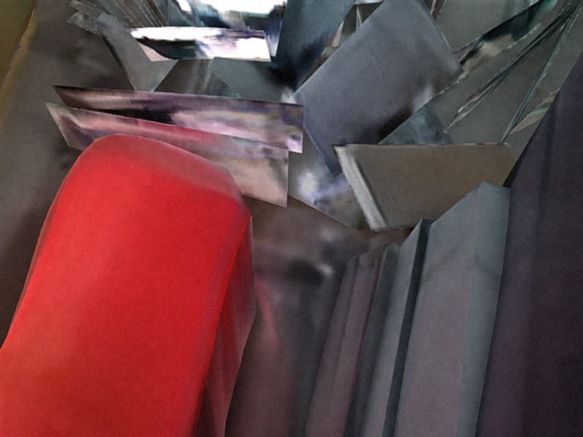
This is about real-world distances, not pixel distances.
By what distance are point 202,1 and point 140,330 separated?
146mm

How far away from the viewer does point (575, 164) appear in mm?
87

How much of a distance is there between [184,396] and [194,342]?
19 mm

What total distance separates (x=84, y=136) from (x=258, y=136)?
3.82 inches

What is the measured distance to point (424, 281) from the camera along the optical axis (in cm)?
14.5

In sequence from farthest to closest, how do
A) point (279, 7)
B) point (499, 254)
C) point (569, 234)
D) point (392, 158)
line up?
point (392, 158)
point (279, 7)
point (499, 254)
point (569, 234)

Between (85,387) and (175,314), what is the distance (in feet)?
0.121

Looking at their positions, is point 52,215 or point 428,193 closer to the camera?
point 52,215

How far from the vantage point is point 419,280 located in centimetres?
15.0

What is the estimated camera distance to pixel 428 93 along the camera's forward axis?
0.224 metres

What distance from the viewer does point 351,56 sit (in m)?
0.216

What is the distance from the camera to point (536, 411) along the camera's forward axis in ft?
0.240

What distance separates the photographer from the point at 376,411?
5.55 inches

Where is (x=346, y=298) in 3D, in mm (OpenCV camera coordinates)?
(28, 40, 211)

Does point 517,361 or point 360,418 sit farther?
point 360,418

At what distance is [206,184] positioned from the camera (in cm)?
18.0

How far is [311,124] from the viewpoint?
0.710ft

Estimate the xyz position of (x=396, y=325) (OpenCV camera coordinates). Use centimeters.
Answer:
(3.8, 3.8, 15.0)

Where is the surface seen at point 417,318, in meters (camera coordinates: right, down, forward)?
(0.042, 0.033, 0.140)

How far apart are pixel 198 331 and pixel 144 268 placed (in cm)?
3.1

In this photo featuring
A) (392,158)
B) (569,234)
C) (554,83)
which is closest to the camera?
(569,234)

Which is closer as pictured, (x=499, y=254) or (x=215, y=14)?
(x=499, y=254)
